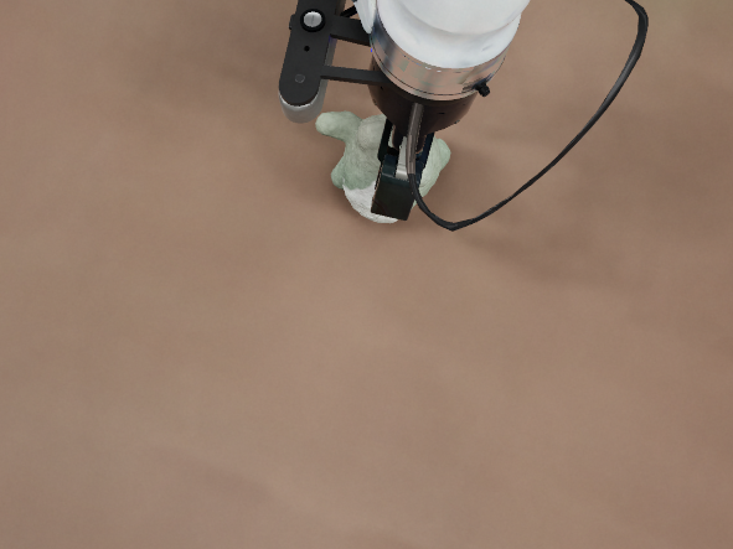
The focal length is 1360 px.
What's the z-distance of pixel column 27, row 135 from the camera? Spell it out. One thousand one hundred twenty-three millimetres
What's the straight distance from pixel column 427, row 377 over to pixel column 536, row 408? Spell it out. Eighty-six millimetres
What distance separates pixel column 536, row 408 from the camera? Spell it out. One thousand thirty-three millimetres
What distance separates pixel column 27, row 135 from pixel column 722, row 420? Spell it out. Five hundred ninety-nine millimetres
